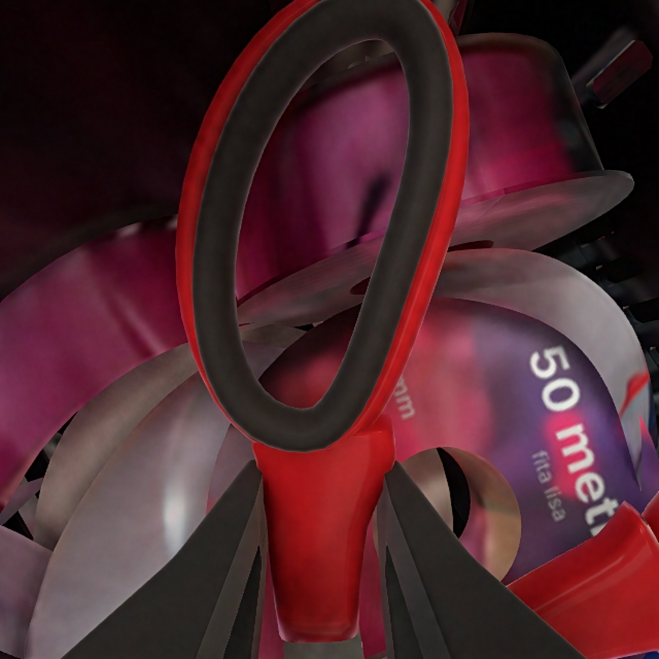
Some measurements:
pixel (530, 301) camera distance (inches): 5.1
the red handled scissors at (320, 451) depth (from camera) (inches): 3.8
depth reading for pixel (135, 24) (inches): 3.4
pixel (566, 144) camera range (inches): 4.5
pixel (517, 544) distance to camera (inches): 5.1
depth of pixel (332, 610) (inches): 3.9
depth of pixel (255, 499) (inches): 3.5
